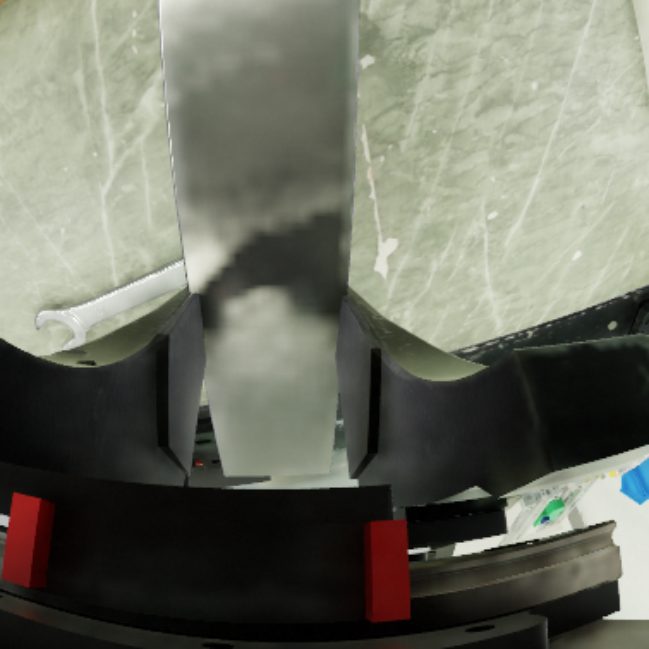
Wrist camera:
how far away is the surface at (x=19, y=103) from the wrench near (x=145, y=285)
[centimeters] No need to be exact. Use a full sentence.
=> The straight-line distance between the wrench near (x=145, y=285) and the surface at (x=19, y=103) is 15 cm.
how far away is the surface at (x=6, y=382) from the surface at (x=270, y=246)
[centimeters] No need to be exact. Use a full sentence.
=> The straight-line distance between the surface at (x=270, y=246) and the surface at (x=6, y=382) is 9 cm.
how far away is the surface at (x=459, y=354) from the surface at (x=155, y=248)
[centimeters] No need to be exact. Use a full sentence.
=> The straight-line distance between the surface at (x=155, y=248) and the surface at (x=459, y=354) is 27 cm.
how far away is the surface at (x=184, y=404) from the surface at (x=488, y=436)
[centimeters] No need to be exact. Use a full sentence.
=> The straight-line distance between the surface at (x=488, y=436) and the surface at (x=184, y=404) is 9 cm.
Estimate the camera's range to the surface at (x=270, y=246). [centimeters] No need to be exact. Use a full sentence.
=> Measured from the camera, the surface at (x=270, y=246) is 12 cm away.
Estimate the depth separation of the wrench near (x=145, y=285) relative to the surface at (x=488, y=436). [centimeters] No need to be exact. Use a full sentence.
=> The distance from the camera to the wrench near (x=145, y=285) minus the distance to the surface at (x=488, y=436) comes out to 23 cm.
